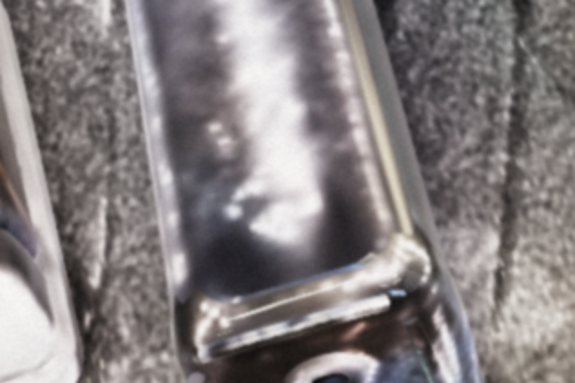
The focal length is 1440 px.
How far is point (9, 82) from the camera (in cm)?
48.9
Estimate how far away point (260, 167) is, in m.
0.363
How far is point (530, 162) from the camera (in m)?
0.468
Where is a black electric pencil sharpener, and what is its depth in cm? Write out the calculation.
Position in the image: (260, 89)
Endpoints: (163, 259), (424, 185)
Size in pixels = √((424 - 163)² + (259 - 185)²) = 271 px
Real size ≈ 6.9 cm
Depth = focal length × real size / size in pixels = 1440 × 6.9 / 271 = 36.7 cm
